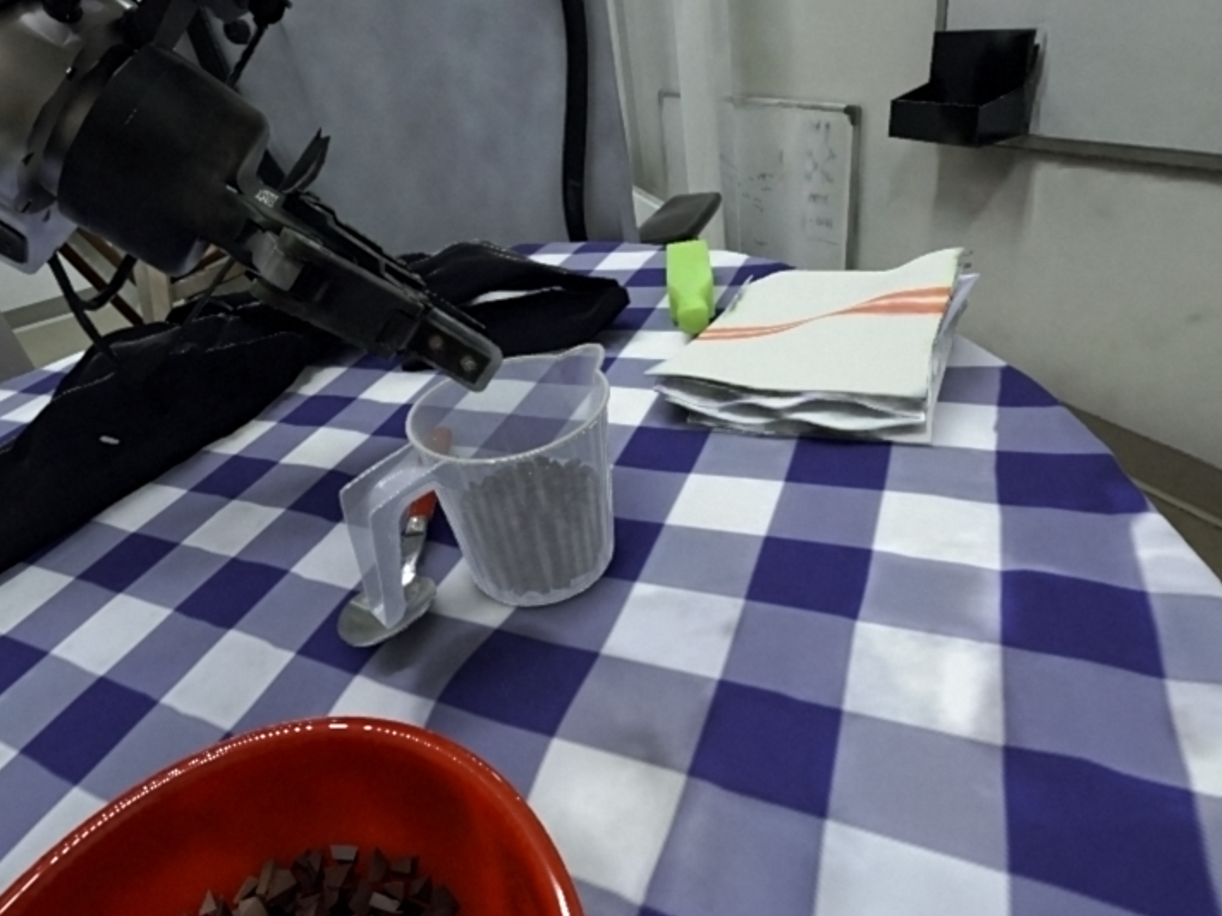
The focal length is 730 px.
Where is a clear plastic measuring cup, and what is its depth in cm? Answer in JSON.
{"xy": [533, 444], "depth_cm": 35.0}
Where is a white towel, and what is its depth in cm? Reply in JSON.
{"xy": [788, 349], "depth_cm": 40.3}
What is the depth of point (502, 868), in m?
0.185
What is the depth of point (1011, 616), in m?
0.265
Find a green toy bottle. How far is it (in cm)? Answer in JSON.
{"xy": [693, 305], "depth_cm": 48.9}
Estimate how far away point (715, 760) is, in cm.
24.1
